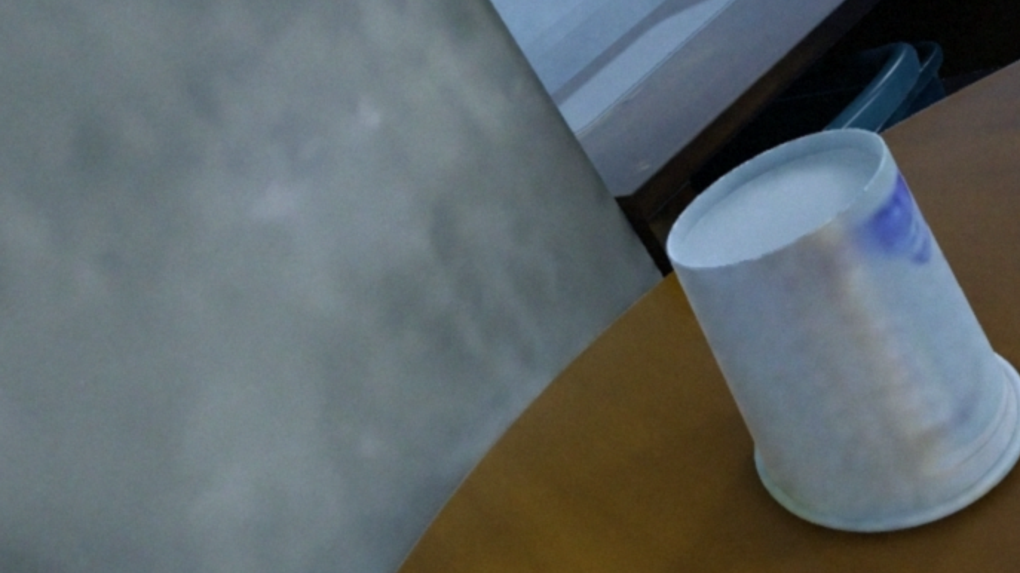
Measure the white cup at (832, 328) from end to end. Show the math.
Actual size: about 9.6 cm
Opposite edges: (738, 166), (942, 517)
Size in the image = sqrt((942 - 738)^2 + (517 - 166)^2) = 406 px
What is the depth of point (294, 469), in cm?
25.5
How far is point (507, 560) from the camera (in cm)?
22.0
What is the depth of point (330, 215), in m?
0.243
